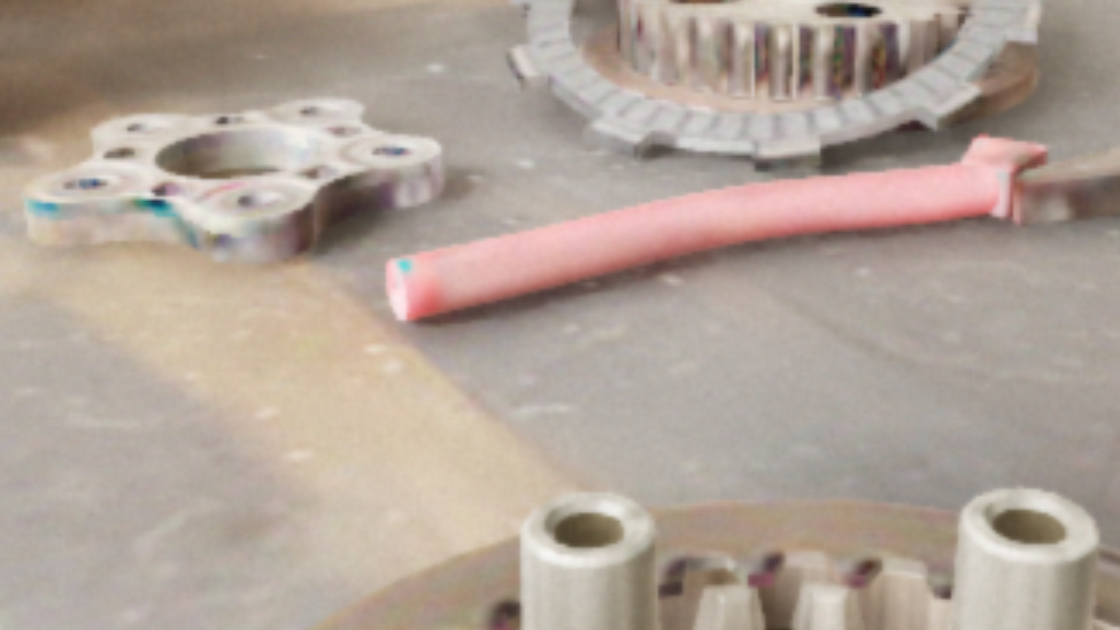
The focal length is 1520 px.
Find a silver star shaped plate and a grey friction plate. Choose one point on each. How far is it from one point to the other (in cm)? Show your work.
Silver star shaped plate: at (236, 215), depth ≈ 25.4 cm
Grey friction plate: at (949, 101), depth ≈ 30.3 cm
Difference in the image plane ≈ 13.1 cm
Depth difference = 30.3 - 25.4 = 4.9 cm
Total distance = √(difference in the image plane² + depth difference²) = √(13.1² + 4.9²) = 14.0 cm
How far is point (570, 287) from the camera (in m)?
0.246
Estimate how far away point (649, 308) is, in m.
0.238
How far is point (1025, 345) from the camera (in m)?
0.224
